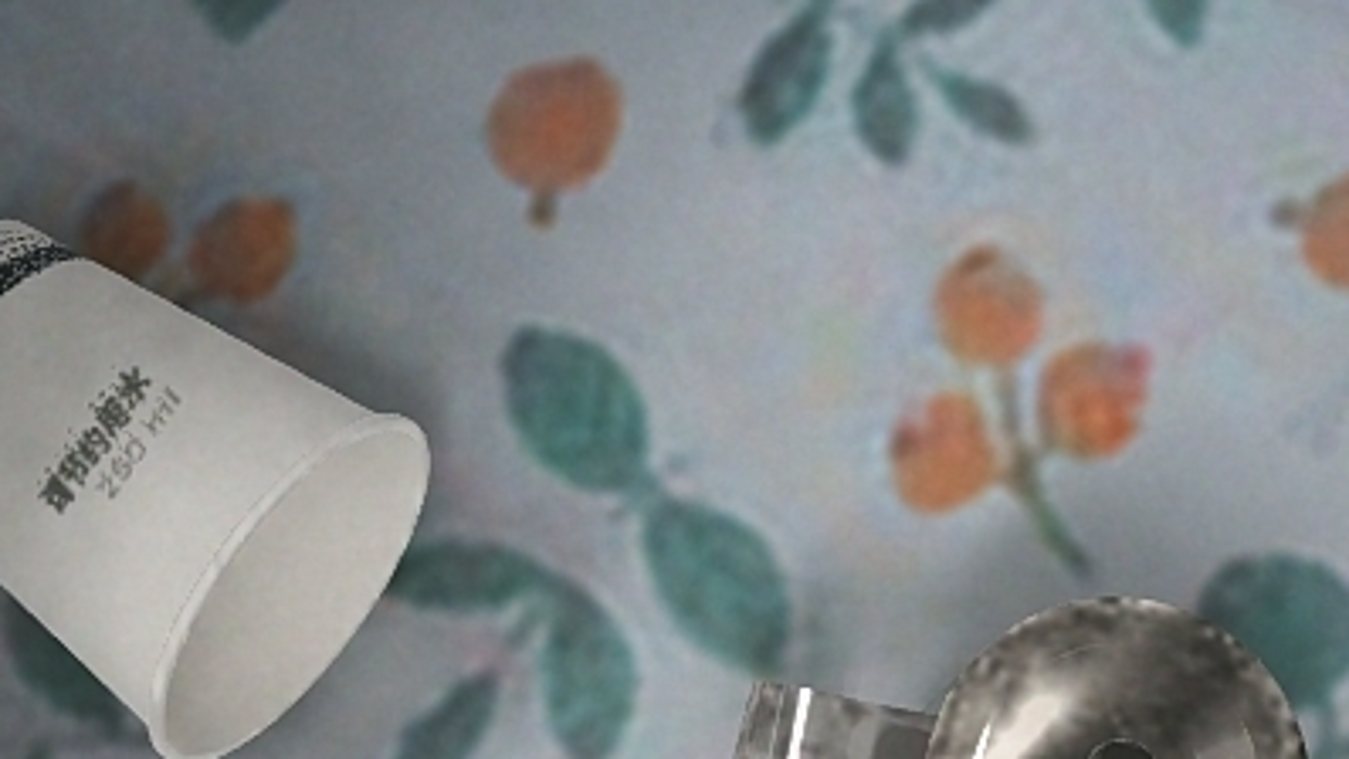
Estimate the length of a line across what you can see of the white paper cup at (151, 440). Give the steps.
True span ≈ 6.2 cm
Opposite edges: (3, 589), (246, 346)
Span in the image = √((246 − 3)² + (589 − 346)²) = 344 px
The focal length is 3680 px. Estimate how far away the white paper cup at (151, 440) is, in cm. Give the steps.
Distance = focal length × true span ÷ span in the image = 3680 × 6.2 ÷ 344 = 66.3 cm
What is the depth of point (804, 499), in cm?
70.5
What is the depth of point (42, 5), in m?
0.725
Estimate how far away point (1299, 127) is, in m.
0.710
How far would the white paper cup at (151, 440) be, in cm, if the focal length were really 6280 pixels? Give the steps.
Distance = focal length × true span ÷ span in the image = 6280 × 6.2 ÷ 344 = 113.2 cm
